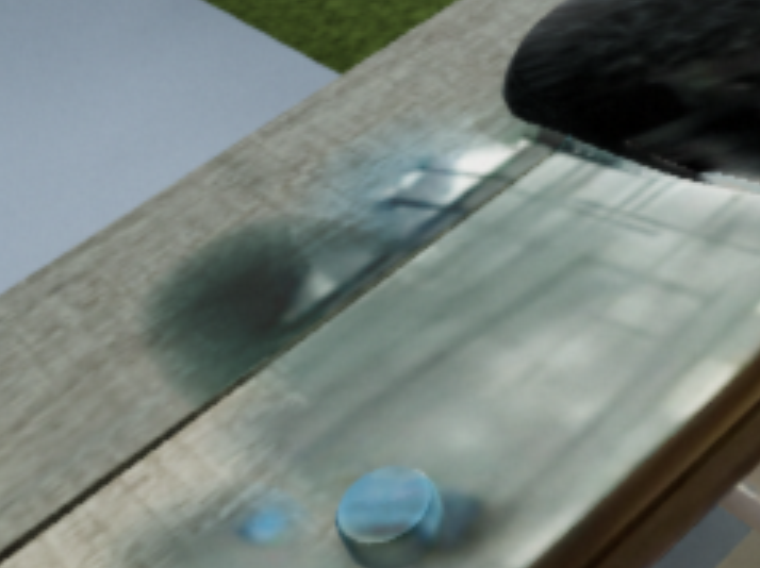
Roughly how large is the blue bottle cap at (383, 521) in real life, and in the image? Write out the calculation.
Real size: about 3.1 cm
Edge pixels: (341, 543), (436, 495)
Size in pixels = sqrt((436 - 341)^2 + (543 - 495)^2) = 106 px
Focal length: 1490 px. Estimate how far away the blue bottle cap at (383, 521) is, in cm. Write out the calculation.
Distance from the camera = focal length * real size / size in pixels = 1490 * 3.1 / 106 = 43.6 cm
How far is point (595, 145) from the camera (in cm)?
58.9
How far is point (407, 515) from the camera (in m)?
0.45
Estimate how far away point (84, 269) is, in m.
0.60
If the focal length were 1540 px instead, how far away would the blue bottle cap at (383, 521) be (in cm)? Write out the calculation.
Distance from the camera = focal length * real size / size in pixels = 1540 * 3.1 / 106 = 45.0 cm
